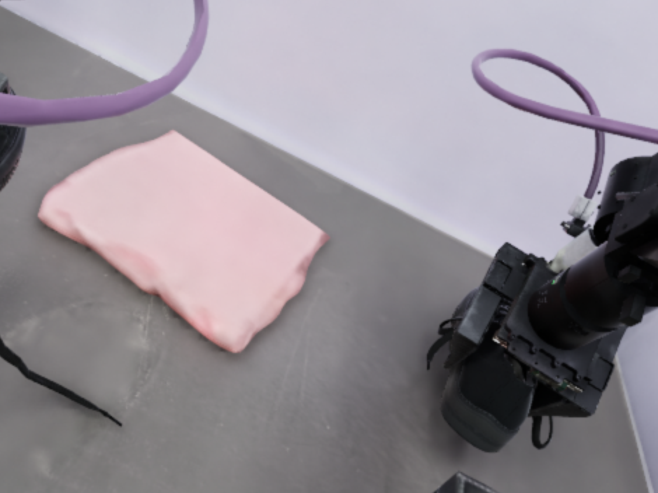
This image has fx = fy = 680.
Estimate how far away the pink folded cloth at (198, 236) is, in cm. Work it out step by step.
Actual size: about 24.8 cm
Edges: (91, 162), (288, 300)
Size in pixels = sqrt((288 - 91)^2 + (300 - 162)^2) = 241 px
Distance from the camera = focal length * actual size / size in pixels = 680 * 24.8 / 241 = 70.0 cm
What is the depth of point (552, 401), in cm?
57.8
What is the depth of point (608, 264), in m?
0.462
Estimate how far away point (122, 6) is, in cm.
87.9
